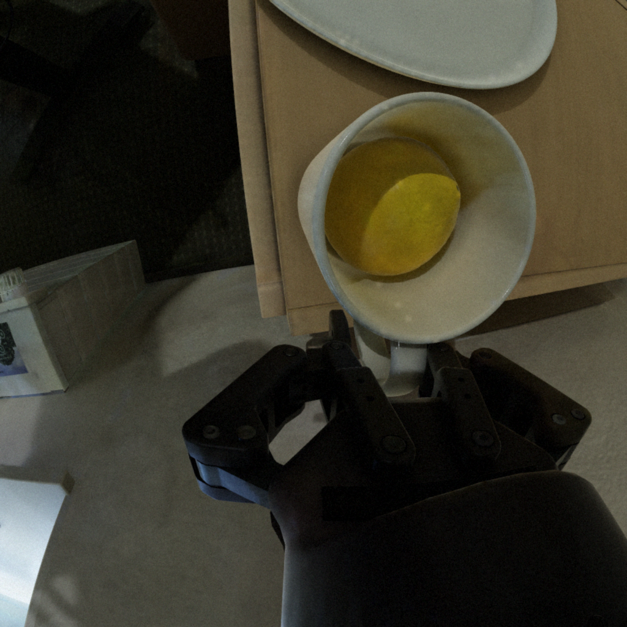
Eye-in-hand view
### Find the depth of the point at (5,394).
0.309 m

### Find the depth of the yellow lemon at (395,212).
0.124 m

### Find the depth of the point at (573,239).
0.231 m

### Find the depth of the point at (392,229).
0.128 m

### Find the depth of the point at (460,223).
0.151 m

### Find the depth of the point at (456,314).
0.126 m

